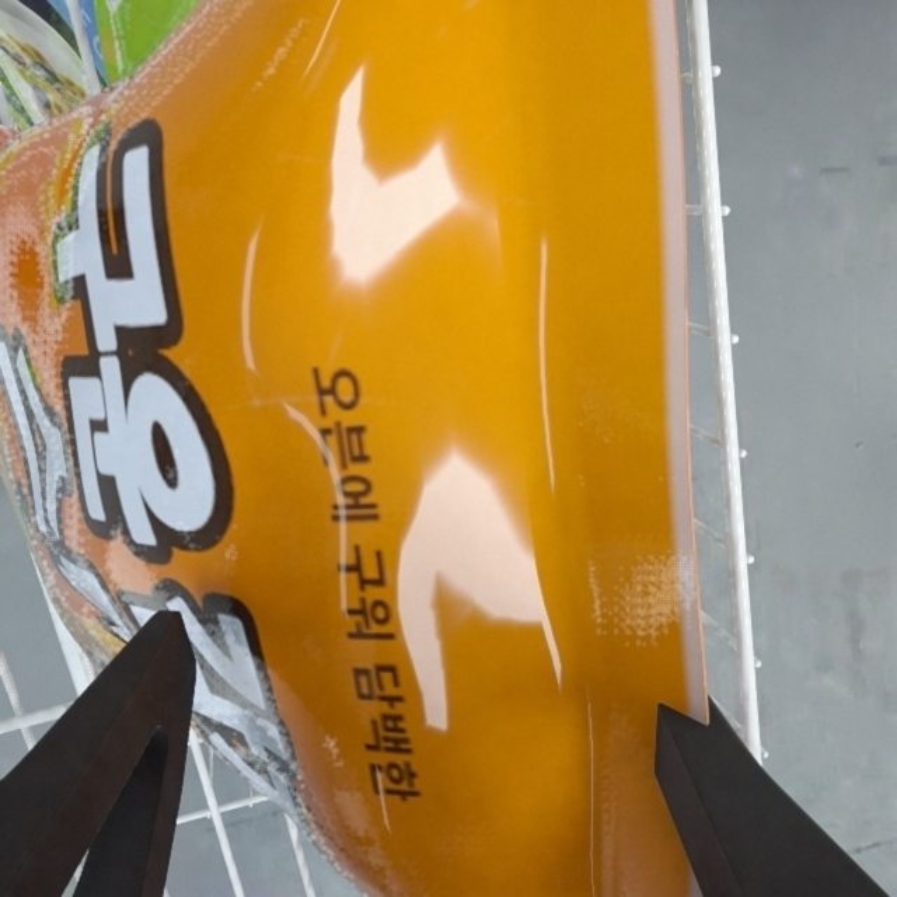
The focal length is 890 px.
How much reach is still needed along the approach axis to get level with the snack rack at x=709, y=201? about 9.0 centimeters
How far does the snack rack at x=709, y=201 sit to either side of the jaws? 5.9 centimeters right
How far sideways must you move the gripper to be aligned with the spot at pixel x=150, y=341? 3.2 centimeters left
you're the gripper. is the spot at pixel x=387, y=133 less than 5 centimeters from your fingertips? Write 1 for yes and 0 for no. 0
How far in front of the tool tip does the spot at pixel x=150, y=341 sit along the gripper's axis, ignoring sideways offset? about 2.0 centimeters
What's the sideways correction so the jaws line up with the spot at pixel x=289, y=338? 1.2 centimeters left
